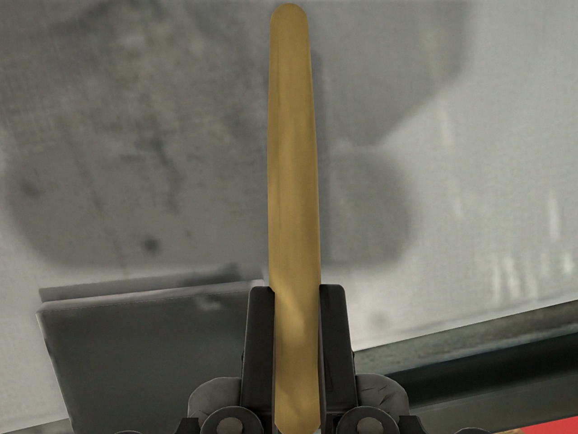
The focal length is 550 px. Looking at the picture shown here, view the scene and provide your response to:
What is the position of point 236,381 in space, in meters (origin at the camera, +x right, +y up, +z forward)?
(-0.011, -0.036, 0.119)

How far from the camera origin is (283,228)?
13.1 cm

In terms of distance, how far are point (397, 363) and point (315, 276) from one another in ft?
0.520

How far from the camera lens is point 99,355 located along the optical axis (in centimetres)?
19.4

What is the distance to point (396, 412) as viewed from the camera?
114 mm

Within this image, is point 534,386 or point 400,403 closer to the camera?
point 400,403

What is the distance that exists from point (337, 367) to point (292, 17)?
7.6 centimetres

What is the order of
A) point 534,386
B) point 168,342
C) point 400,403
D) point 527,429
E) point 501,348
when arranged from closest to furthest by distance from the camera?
point 400,403 < point 168,342 < point 534,386 < point 501,348 < point 527,429

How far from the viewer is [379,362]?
276mm

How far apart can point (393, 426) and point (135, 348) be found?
114mm

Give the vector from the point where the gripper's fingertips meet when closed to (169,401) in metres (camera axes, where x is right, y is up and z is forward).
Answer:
(-0.046, -0.043, 0.054)

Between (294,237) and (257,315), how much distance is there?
2.1 centimetres

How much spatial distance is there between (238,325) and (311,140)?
8.7cm

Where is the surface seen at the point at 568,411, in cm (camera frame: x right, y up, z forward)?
(12.7, -8.8, 24.8)

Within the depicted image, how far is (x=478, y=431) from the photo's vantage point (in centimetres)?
10.5

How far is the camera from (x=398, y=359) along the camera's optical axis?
27.6 centimetres

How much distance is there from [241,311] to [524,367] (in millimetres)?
143

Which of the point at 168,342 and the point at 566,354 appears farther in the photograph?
the point at 566,354

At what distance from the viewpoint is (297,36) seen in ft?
0.386

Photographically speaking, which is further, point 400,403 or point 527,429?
point 527,429

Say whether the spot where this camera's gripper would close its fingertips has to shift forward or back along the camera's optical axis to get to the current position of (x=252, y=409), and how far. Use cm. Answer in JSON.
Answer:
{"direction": "back", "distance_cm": 3.5}

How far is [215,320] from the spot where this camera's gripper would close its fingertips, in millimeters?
50

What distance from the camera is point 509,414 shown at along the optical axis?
249mm

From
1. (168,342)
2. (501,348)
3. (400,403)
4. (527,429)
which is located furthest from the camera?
(527,429)

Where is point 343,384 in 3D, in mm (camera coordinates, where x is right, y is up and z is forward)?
(12, -35, 116)

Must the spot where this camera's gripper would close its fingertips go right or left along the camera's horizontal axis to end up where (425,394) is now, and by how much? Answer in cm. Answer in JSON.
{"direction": "right", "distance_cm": 6.0}

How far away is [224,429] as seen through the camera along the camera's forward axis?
4.10 inches
